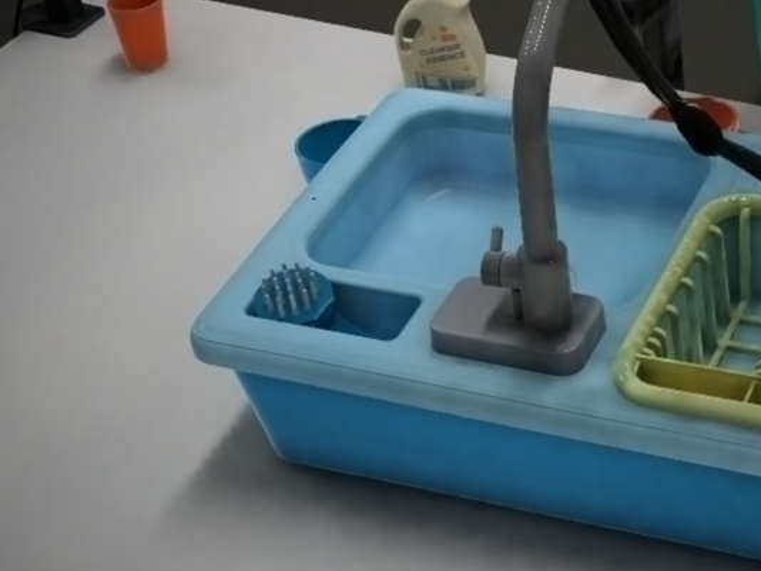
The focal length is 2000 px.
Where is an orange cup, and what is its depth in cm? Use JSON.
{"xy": [140, 29], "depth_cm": 146.8}
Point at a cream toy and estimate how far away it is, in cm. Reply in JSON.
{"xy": [441, 57], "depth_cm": 140.5}
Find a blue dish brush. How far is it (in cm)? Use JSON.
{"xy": [282, 295], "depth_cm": 106.9}
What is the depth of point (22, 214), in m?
1.343
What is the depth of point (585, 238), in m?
1.192
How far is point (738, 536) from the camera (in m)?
1.006
